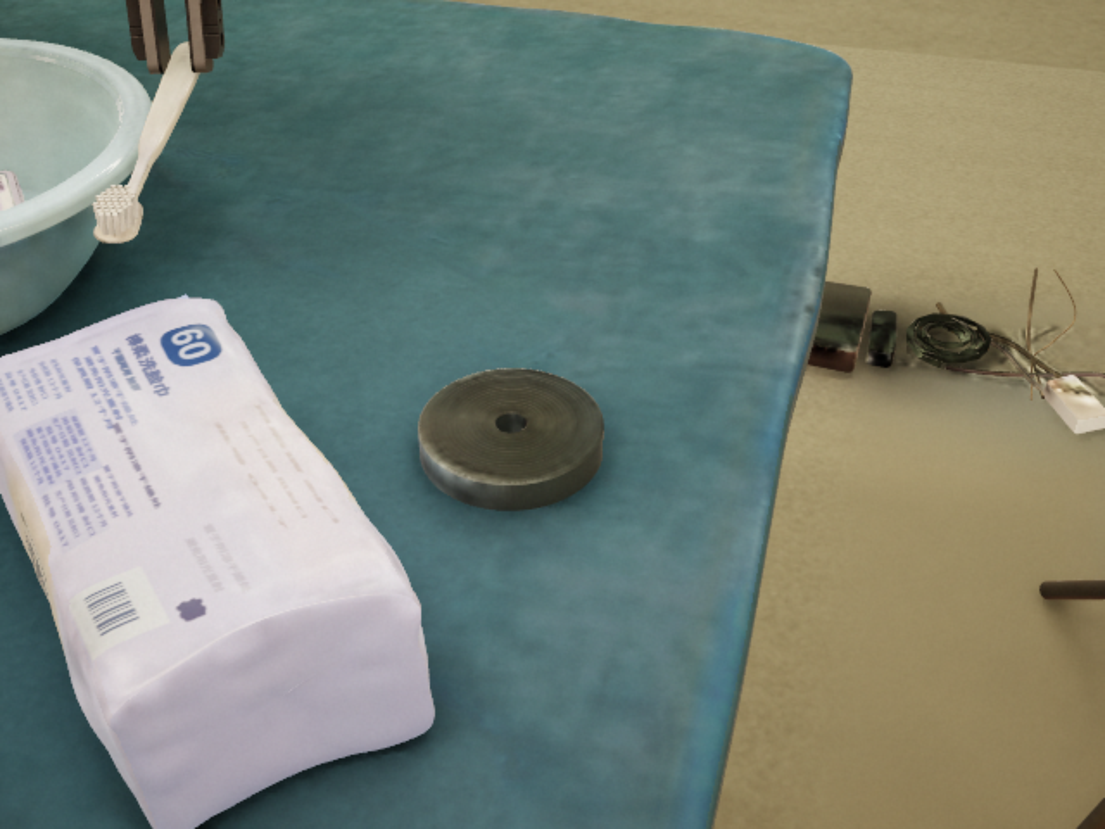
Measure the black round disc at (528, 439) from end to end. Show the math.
Physical span ~ 8.4 cm
Opposite edges: (419, 439), (602, 439)
Span in pixels = 602 - 419 = 183 px
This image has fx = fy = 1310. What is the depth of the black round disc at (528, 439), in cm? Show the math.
Distance = focal length * physical span / span in pixels = 1310 * 8.4 / 183 = 60.1 cm
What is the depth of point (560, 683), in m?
0.52
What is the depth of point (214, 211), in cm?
80.5
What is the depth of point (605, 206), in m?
0.81
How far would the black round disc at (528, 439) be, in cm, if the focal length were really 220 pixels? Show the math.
Distance = focal length * physical span / span in pixels = 220 * 8.4 / 183 = 10.1 cm
